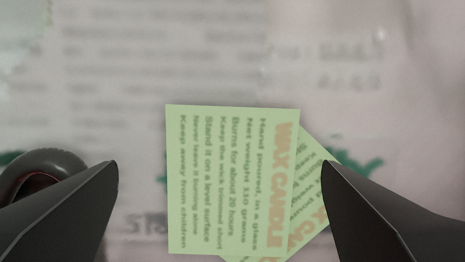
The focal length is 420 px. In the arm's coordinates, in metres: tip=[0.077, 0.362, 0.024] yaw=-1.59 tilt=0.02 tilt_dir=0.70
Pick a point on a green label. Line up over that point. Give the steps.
Green label: pixel (243, 184)
Going straight down, the gripper lands at: (223, 130)
Offset right in the image ≈ 0.004 m
Offset up in the image ≈ -0.015 m
Image right, in the arm's axes = (cos(yaw), sin(yaw)) = (cos(-1.59), sin(-1.59)) = (-0.019, -1.000)
Image up, in the arm's axes = (-sin(yaw), cos(yaw)) = (1.000, -0.019)
Move = offset right × image right + offset up × image up = 0.004 × (-0.019, -1.000) + (-0.015) × (1.000, -0.019) = (-0.015, -0.004) m
Target = tip + move = (0.077, 0.362) + (-0.015, -0.004) = (0.062, 0.358) m
Length of the move = √((-0.015)² + (-0.004)²) = 0.016 m
Lined up to begin with (within 0.02 m)? 0.016 < 0.02, so yes
